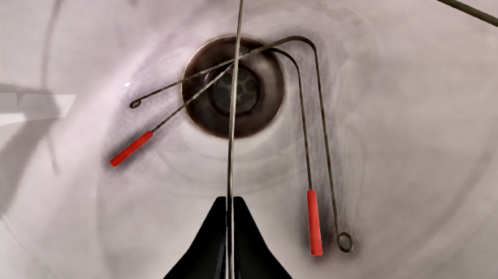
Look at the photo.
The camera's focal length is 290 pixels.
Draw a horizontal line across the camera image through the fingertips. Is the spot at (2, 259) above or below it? below
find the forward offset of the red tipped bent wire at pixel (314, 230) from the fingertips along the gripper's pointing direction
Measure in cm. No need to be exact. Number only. 3
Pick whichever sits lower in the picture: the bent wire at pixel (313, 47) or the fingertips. the fingertips
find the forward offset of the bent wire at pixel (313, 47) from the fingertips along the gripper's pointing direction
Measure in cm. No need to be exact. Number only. 11
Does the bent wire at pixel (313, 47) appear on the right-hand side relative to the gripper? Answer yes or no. yes
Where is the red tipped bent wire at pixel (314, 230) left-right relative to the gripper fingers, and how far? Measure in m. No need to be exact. right by 0.04
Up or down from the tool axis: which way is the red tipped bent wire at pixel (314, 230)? down
